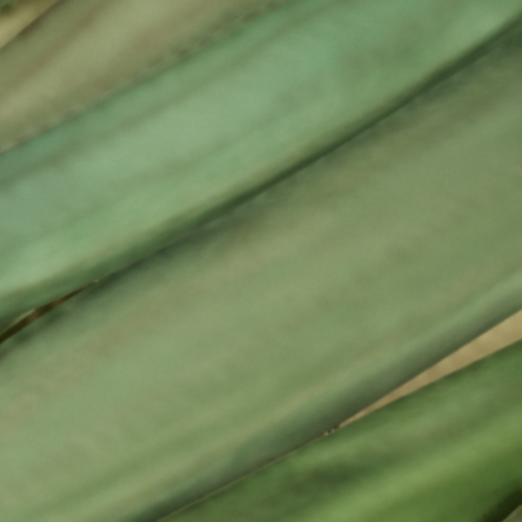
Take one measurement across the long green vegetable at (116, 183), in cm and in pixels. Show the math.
Real span ≈ 3.1 cm
Endpoints: (75, 107), (153, 252)
Apparent span = √((153 - 75)² + (252 - 107)²) = 165 px
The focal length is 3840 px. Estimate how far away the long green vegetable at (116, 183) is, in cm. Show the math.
Distance from the camera = focal length × real span / apparent span = 3840 × 3.1 / 165 = 72.1 cm
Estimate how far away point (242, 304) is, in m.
0.715
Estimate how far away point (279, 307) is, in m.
0.716
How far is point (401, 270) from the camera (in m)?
0.726
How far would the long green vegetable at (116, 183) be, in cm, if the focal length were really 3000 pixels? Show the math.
Distance from the camera = focal length × real span / apparent span = 3000 × 3.1 / 165 = 56.4 cm
